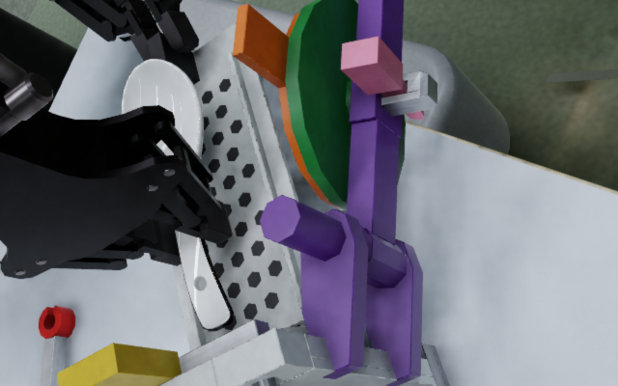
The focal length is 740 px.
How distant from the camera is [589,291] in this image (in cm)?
31.2

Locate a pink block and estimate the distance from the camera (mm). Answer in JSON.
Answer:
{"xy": [369, 60], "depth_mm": 269}

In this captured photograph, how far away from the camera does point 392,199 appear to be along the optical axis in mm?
299

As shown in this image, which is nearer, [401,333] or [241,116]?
[401,333]

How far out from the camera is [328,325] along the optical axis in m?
0.254

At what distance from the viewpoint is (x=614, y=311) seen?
30.5 cm

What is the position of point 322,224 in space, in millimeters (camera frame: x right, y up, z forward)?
(4, -10, 247)

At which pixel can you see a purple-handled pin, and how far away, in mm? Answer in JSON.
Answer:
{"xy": [316, 240], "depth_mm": 246}

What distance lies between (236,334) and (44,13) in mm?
1587

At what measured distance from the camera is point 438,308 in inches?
13.62

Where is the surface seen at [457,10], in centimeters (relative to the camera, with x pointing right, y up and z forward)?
(22.2, 27.4, 111.3)

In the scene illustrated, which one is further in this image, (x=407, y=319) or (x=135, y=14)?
(x=135, y=14)

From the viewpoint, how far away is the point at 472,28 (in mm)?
1091

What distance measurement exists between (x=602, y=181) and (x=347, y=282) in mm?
769

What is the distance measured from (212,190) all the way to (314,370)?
145 millimetres

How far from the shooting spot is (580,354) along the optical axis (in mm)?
307

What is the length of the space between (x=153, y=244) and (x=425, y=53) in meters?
0.561

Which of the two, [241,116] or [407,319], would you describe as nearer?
[407,319]

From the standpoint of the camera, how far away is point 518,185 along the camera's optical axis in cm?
34.1
